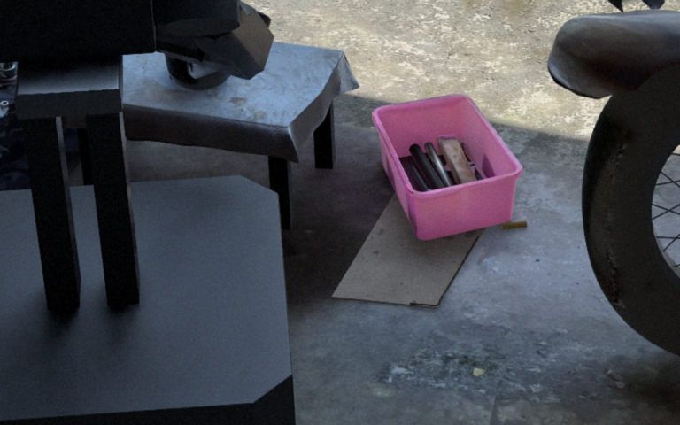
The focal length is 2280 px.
what is distance of the brown cardboard sheet near column 405, row 274 to the camera
Give it in m. Answer in JSON. -> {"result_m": 4.02}
Distance of the brown cardboard sheet near column 405, row 274 relative to the surface at column 24, row 293, in m? Answer in JSON. -> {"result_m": 0.73}
Where along the depth axis is the surface at column 129, row 409, counting from the camera, in m? Answer in JSON. -> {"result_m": 3.38}
how far away is the surface at column 129, row 409 from the surface at column 258, row 416
Give it in m. Answer in JSON. -> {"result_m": 0.19}
